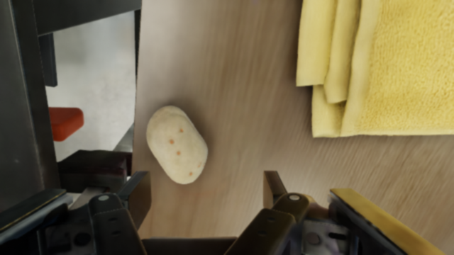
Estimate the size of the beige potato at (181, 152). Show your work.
Real span: about 5.7 cm
Endpoints: (154, 112), (198, 176)
Span in pixels = sqrt((198 - 154)^2 + (176 - 112)^2) = 78 px
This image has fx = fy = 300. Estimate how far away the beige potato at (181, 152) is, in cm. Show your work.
Distance from the camera = focal length * real span / span in pixels = 300 * 5.7 / 78 = 21.9 cm
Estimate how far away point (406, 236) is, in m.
0.085
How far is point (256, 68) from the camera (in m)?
0.217
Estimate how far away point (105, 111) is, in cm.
99.8
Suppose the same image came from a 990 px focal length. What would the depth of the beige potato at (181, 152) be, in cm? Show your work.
Distance from the camera = focal length * real span / span in pixels = 990 * 5.7 / 78 = 72.3 cm
